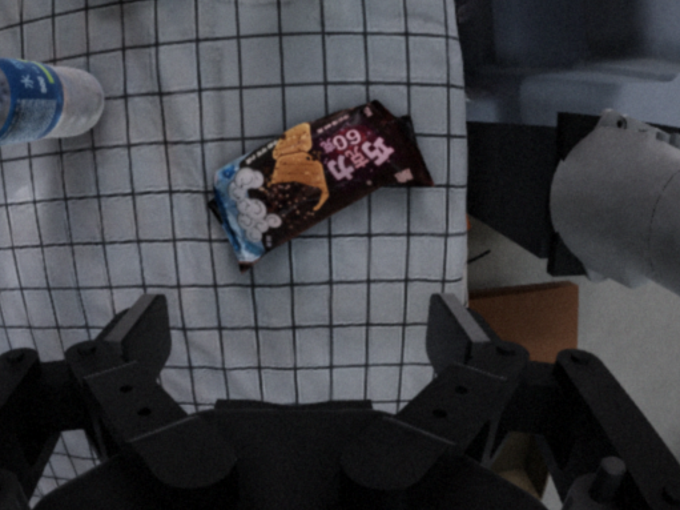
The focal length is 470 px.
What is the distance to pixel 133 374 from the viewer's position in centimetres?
8.2

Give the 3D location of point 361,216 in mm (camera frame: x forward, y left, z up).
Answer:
(442, -20, 36)

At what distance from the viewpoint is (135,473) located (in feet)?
0.209

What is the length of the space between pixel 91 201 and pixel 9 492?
0.412 m

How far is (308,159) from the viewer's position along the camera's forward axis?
388 mm

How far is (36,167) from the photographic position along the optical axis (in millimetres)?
398

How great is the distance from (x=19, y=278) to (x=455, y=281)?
469mm

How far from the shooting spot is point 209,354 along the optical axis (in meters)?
0.470

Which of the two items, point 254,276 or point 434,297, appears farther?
point 254,276

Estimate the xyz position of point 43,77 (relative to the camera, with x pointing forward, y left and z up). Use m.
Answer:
(0.271, 0.209, 0.130)

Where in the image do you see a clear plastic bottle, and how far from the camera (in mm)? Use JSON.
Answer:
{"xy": [40, 93], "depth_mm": 265}

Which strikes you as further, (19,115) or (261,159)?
(261,159)

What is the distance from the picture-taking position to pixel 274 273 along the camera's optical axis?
45.0cm

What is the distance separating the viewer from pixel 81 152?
399 mm

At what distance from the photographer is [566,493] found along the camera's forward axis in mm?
85

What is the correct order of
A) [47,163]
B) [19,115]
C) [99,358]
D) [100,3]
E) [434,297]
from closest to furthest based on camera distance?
[99,358]
[434,297]
[19,115]
[100,3]
[47,163]

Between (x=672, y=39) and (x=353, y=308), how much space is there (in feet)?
1.552

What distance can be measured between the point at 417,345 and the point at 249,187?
0.240m
